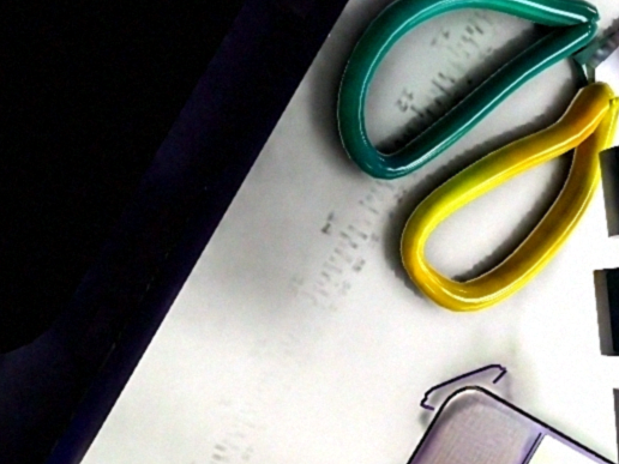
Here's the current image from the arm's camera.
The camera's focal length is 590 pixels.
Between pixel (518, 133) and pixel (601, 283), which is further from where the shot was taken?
pixel (518, 133)
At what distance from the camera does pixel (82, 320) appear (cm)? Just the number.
90.6
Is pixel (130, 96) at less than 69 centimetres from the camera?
yep
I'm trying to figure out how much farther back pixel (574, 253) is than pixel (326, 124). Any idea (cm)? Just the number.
5.0
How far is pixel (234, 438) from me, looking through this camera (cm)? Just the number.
21.0
